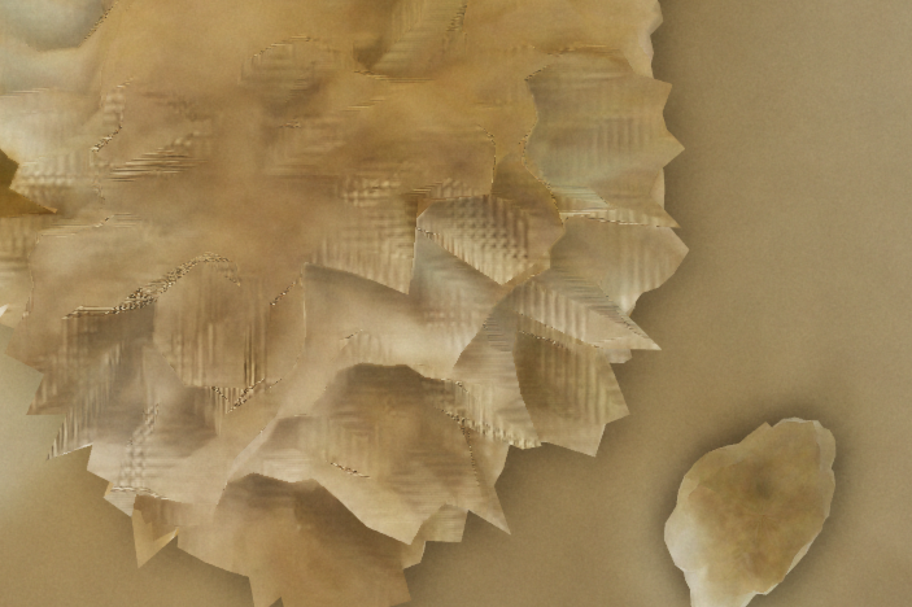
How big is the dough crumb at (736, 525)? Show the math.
Physical span ≈ 1.6 cm
Edge pixels: (673, 559), (834, 474)
Span in pixels = √((834 − 673)² + (559 − 474)²) = 182 px
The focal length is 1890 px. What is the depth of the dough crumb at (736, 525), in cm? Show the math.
Distance from the camera = focal length × physical span ÷ span in pixels = 1890 × 1.6 ÷ 182 = 16.6 cm
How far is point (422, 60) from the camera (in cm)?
12.9
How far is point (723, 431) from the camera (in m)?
0.167
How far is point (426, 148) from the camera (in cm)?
12.4
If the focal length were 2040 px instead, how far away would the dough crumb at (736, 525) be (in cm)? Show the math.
Distance from the camera = focal length × physical span ÷ span in pixels = 2040 × 1.6 ÷ 182 = 17.9 cm
